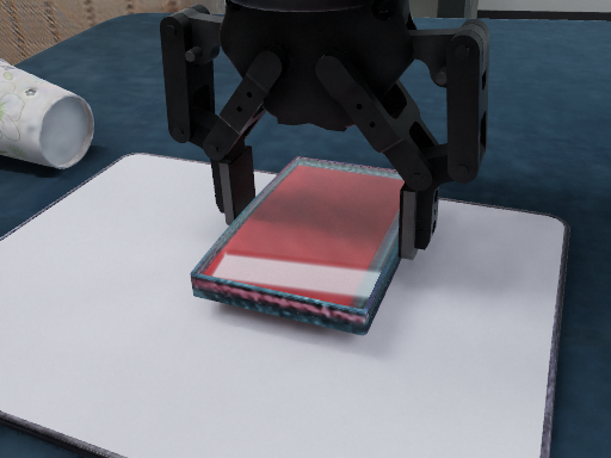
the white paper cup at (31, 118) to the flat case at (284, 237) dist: 21.4 centimetres
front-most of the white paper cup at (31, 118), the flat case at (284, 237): The flat case
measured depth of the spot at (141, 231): 34.8 centimetres
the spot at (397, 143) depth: 25.4 centimetres
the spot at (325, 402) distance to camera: 23.8 centimetres
